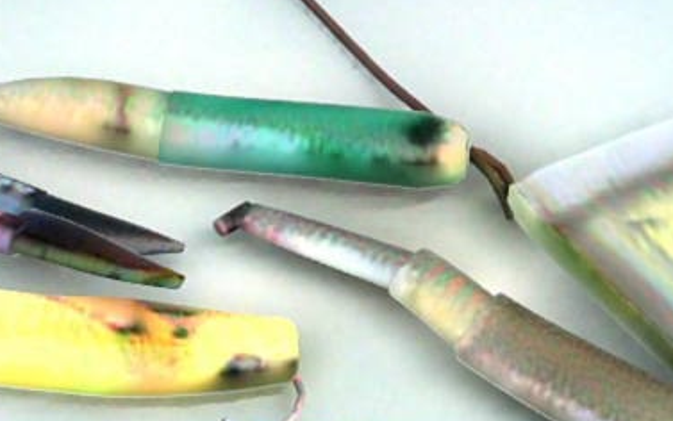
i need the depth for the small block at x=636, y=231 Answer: It's about 97.3 cm away.
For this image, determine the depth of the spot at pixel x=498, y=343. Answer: 94.7 cm, roughly.
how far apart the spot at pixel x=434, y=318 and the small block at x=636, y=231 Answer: They're about 5.1 cm apart.
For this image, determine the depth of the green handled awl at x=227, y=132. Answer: Its depth is about 98.1 cm.
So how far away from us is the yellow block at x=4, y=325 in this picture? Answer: The camera is 93.8 cm from the yellow block at x=4, y=325.
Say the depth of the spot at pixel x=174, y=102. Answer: It's about 98.5 cm away.
